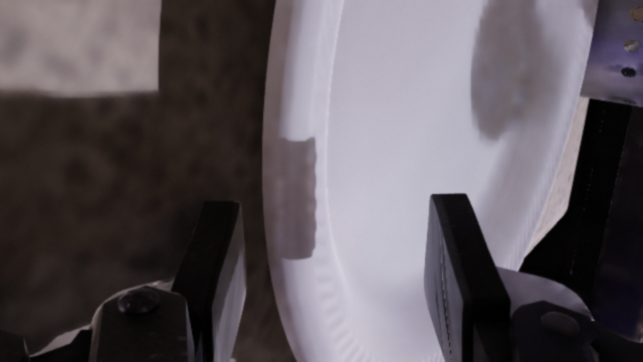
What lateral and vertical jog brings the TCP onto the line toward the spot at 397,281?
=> About 22 millimetres to the right and 52 millimetres down.
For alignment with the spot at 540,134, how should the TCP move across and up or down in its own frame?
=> Aligning the claw with the spot at 540,134 in the end effector's frame takes 91 millimetres to the right and 28 millimetres down.
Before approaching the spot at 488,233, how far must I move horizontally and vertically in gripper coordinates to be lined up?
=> The in-plane displacement from the gripper axis to the spot at 488,233 amounts to 65 millimetres to the right and 61 millimetres down.
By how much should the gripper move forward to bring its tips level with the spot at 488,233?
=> About 118 millimetres.
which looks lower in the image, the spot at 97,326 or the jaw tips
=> In the image, the spot at 97,326 appears lower than the jaw tips.
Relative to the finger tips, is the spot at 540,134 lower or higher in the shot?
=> The spot at 540,134 is higher in the shot.
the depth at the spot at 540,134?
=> Roughly 279 millimetres.
